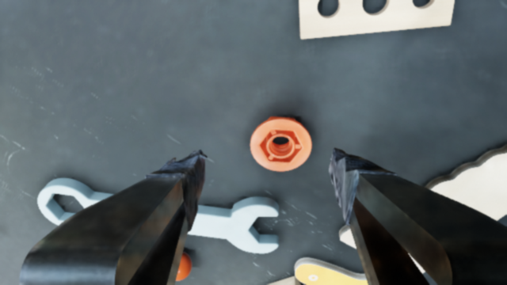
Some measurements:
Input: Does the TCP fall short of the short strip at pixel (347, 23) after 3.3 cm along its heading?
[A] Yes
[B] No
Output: [A]
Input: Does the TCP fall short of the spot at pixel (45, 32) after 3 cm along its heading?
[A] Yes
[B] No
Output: [A]
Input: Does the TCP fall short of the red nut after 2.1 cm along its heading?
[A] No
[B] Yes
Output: [B]
